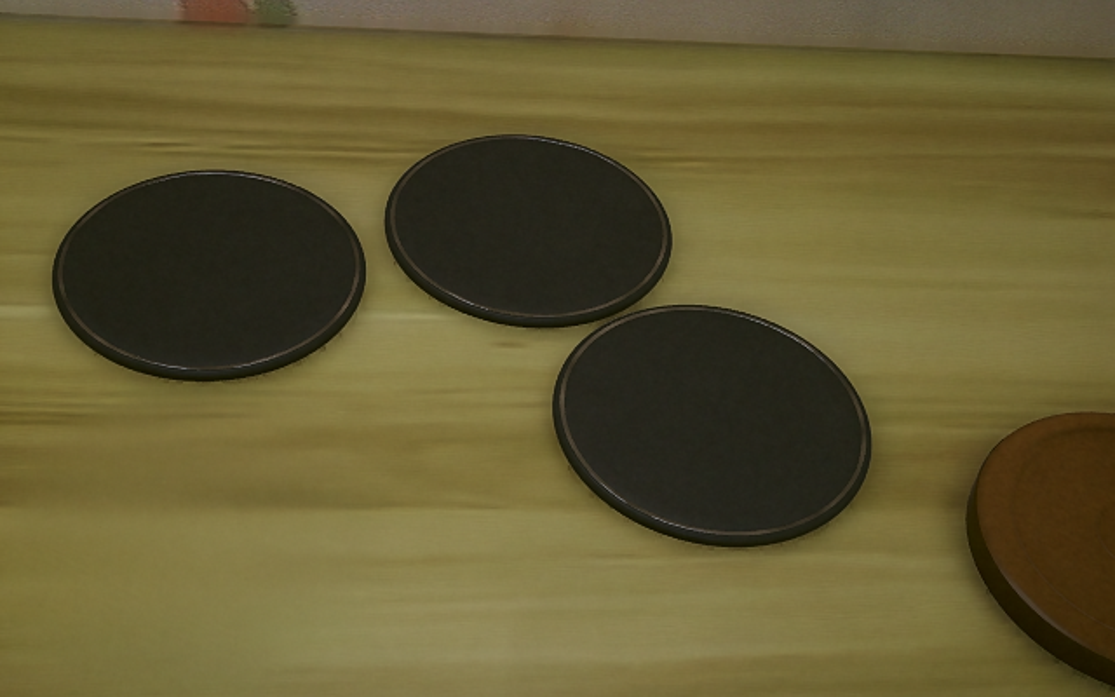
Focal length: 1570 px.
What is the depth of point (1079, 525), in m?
0.51
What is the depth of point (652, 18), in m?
0.70
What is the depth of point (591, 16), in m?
0.70
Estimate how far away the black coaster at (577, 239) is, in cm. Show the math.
Physical span: about 11.0 cm
Edge pixels: (385, 217), (672, 245)
Apparent span = sqrt((672 - 385)^2 + (245 - 217)^2) = 288 px
Distance from the camera = focal length * physical span / apparent span = 1570 * 11.0 / 288 = 60.0 cm
